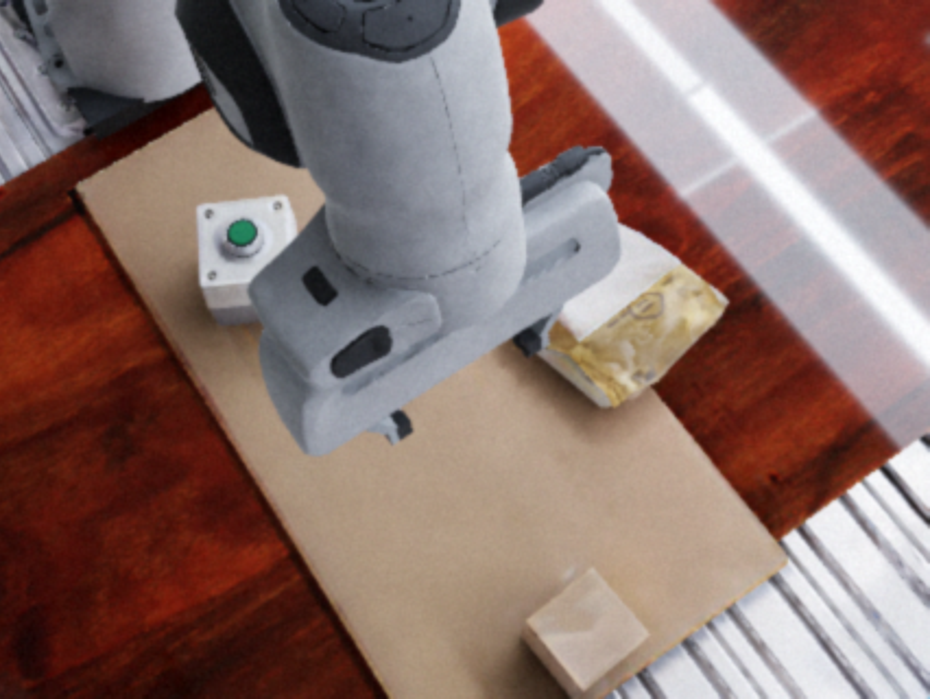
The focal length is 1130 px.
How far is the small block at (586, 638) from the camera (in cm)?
70.0
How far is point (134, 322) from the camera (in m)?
0.918
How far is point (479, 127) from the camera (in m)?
0.428
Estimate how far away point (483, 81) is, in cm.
41.8
